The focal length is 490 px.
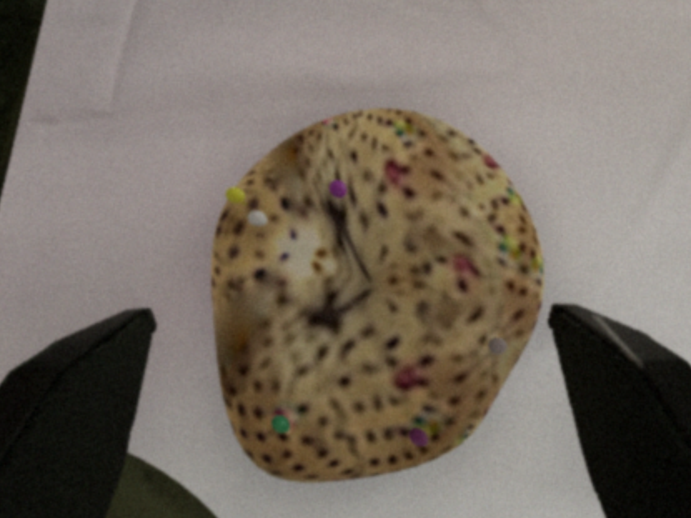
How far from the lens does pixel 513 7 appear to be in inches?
6.06

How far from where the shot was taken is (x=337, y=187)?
0.102 m

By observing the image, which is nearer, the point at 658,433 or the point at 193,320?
the point at 658,433

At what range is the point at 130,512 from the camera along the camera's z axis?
0.402 ft

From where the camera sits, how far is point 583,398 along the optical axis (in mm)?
86

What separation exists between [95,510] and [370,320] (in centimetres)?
5.9

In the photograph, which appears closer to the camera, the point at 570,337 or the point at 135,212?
the point at 570,337

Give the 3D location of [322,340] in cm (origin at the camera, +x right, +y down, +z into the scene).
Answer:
(-0.5, 1.7, 10.4)

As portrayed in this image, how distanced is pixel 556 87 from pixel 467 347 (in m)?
0.091

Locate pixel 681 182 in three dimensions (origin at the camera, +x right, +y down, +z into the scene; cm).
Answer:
(9.4, -2.1, 13.5)

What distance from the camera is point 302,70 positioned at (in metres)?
0.152

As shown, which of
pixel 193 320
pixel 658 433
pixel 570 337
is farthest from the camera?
pixel 193 320

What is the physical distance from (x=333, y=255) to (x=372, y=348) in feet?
0.072

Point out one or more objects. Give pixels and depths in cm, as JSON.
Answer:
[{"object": "beige dotted pincushion", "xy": [317, 302], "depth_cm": 10.6}]

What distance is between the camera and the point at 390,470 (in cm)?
10.6

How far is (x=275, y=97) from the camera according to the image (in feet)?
0.492

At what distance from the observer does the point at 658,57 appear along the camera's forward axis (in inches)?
5.74

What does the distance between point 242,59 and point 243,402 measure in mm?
106
